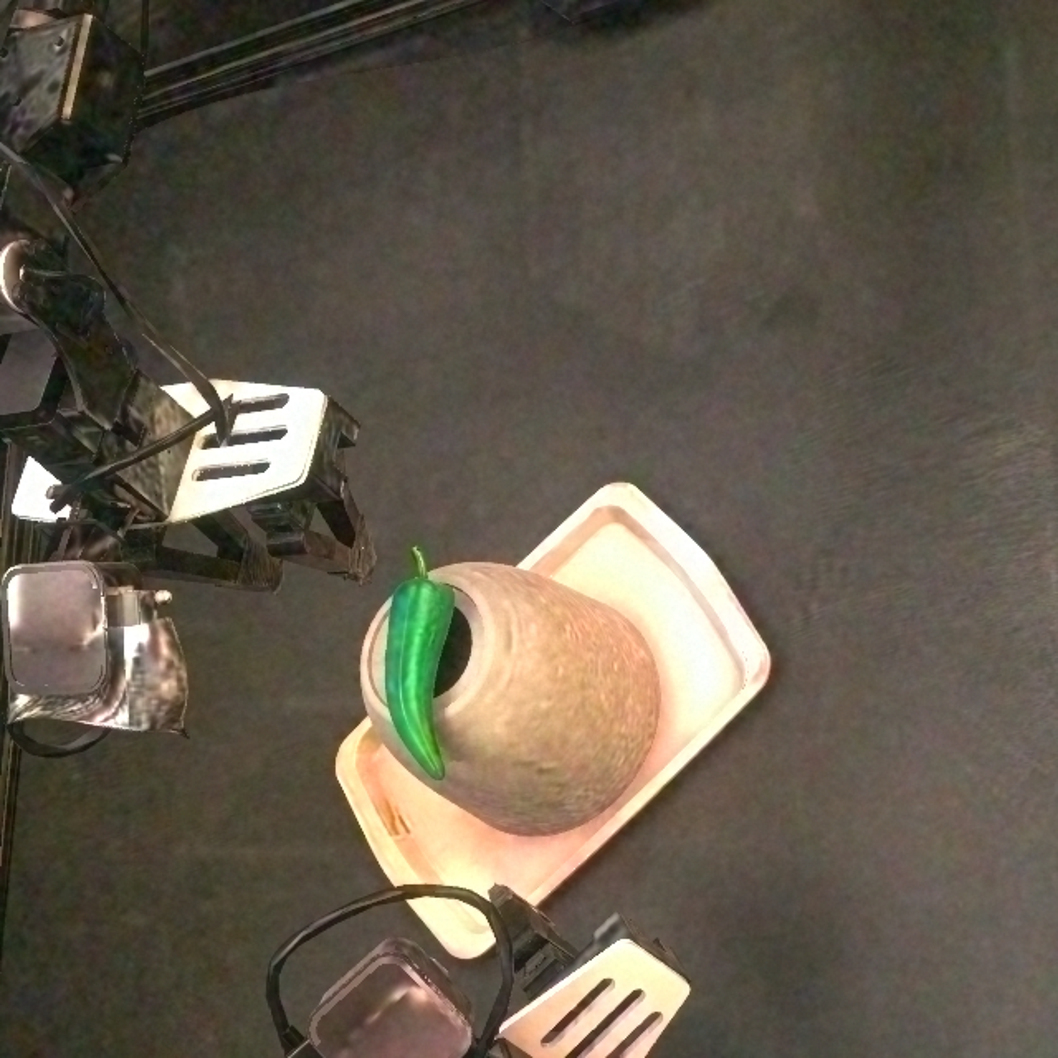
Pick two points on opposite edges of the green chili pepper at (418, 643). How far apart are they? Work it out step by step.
Physical size ≈ 9.2 cm
Edges: (412, 755), (424, 558)
Apparent size = √((424 − 412)² + (755 − 558)²) = 197 px
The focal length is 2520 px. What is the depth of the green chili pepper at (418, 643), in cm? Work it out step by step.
Distance from the camera = focal length × physical size / apparent size = 2520 × 9.2 / 197 = 117.7 cm
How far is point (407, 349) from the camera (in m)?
1.383
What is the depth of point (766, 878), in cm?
115.8
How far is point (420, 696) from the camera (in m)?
1.132
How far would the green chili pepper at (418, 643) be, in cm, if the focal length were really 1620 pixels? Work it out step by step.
Distance from the camera = focal length × physical size / apparent size = 1620 × 9.2 / 197 = 75.7 cm
